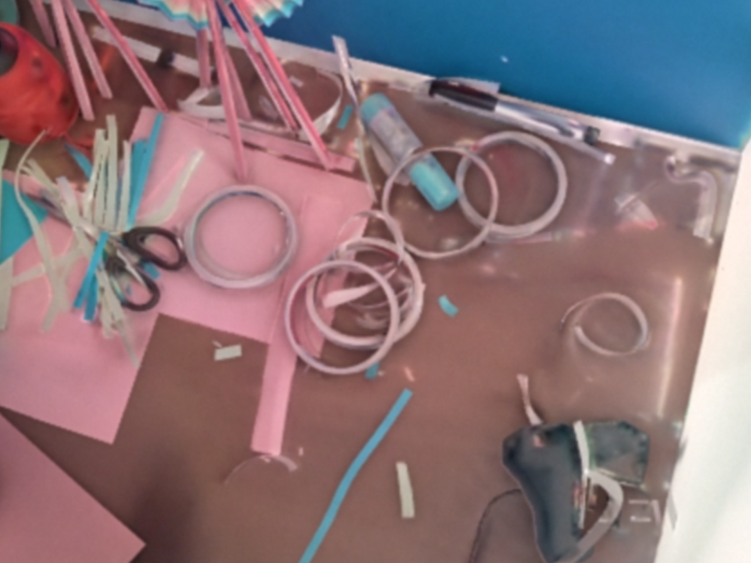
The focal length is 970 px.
Prompt: Could a parallel gripper set to 8 inches close around the white tape roll located at column 326, row 265? Return a boolean.
Response: true

